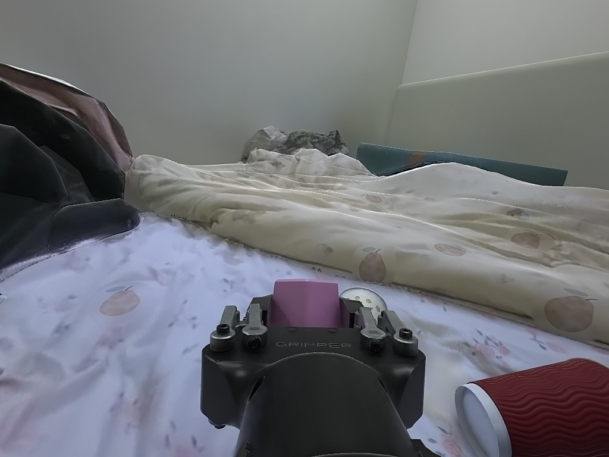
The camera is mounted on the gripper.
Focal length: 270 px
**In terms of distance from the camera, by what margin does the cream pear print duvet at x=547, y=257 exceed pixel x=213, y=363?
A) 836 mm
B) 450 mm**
B) 450 mm

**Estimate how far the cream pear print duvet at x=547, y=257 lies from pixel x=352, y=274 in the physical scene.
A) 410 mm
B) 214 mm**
A) 410 mm

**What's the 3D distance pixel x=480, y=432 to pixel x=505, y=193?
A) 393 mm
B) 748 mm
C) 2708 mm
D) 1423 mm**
B) 748 mm

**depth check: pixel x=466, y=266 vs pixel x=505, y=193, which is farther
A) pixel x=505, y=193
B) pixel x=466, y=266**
A) pixel x=505, y=193

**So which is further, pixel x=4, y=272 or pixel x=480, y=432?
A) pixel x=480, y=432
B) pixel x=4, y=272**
B) pixel x=4, y=272

